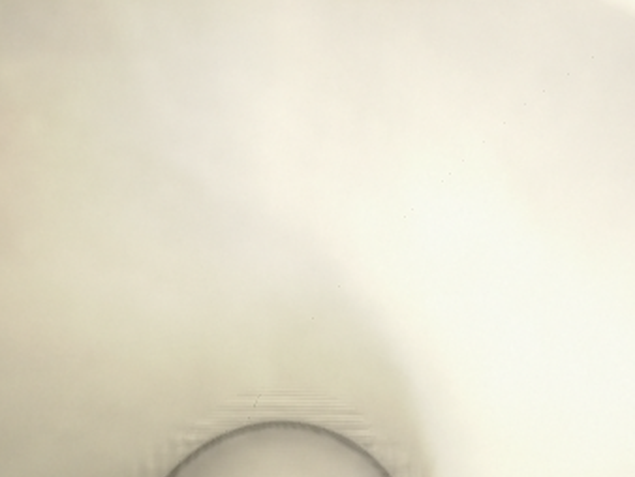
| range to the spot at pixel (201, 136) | 51mm |
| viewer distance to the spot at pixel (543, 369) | 62mm |
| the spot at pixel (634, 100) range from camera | 39mm |
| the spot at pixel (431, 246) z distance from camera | 61mm |
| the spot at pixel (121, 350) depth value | 75mm |
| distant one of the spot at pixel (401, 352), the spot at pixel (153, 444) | The spot at pixel (153, 444) |
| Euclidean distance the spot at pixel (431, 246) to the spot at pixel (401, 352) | 26mm |
